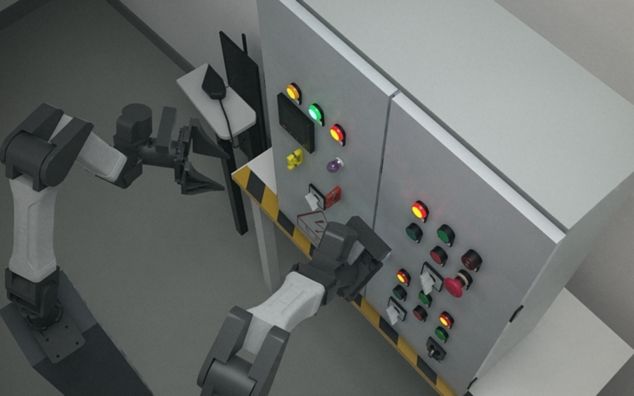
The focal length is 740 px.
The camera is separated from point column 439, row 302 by 142cm.
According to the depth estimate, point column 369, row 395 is 243cm from the camera.
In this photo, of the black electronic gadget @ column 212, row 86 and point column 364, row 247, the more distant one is the black electronic gadget @ column 212, row 86.
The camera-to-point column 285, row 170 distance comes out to 168cm.
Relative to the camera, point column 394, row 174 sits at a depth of 124cm.
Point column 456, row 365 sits 156cm from the camera.
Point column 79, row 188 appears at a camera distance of 282cm.
